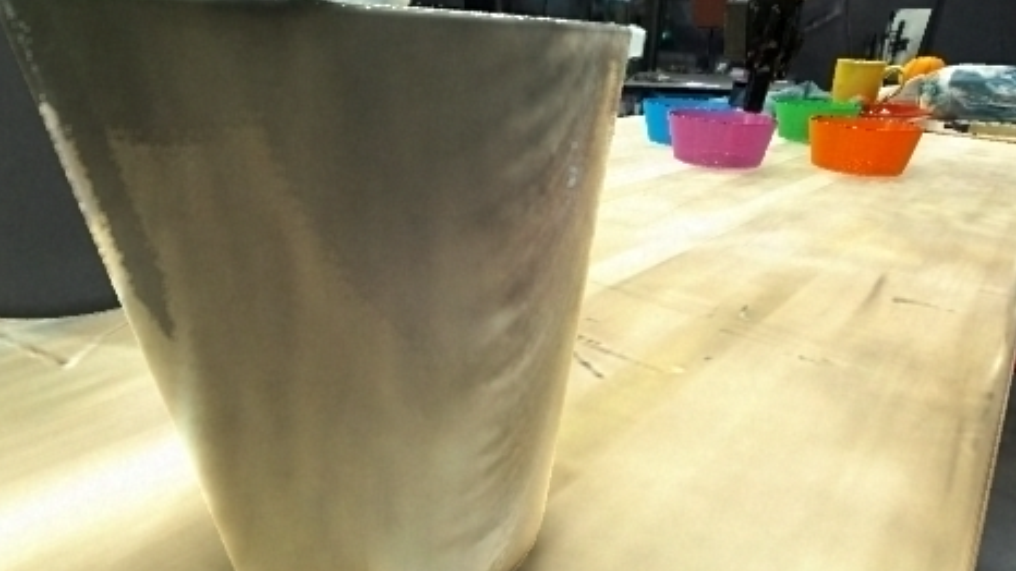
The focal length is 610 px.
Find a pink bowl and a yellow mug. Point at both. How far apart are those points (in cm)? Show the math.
Pink bowl: at (727, 149), depth ~ 62.0 cm
Yellow mug: at (853, 73), depth ~ 111.9 cm
Gap across the image ~ 44.1 cm
Depth gap = 111.9 - 62.0 = 49.9 cm
Straight-line distance = sqrt(gap across the image**2 + depth gap**2) = sqrt(44.1**2 + 49.9**2) = 66.6 cm
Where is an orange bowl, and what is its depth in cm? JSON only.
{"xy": [860, 144], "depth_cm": 62.8}
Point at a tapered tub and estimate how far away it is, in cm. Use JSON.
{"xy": [354, 482], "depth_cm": 10.4}
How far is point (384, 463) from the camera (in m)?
0.103
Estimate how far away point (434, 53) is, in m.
0.074
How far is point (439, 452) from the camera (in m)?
0.106
